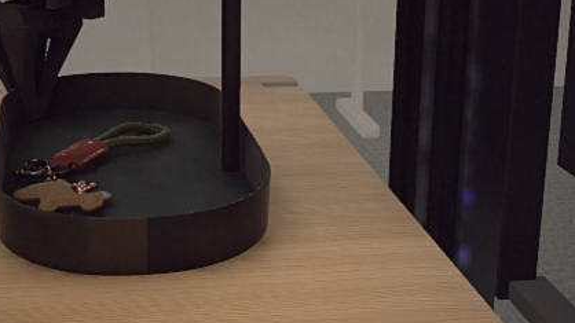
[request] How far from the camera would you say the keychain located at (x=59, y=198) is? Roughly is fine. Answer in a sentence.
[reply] It's roughly 24 inches from the lens.
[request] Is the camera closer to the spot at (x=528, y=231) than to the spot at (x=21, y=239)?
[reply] no
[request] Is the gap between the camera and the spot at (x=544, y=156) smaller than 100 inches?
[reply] yes
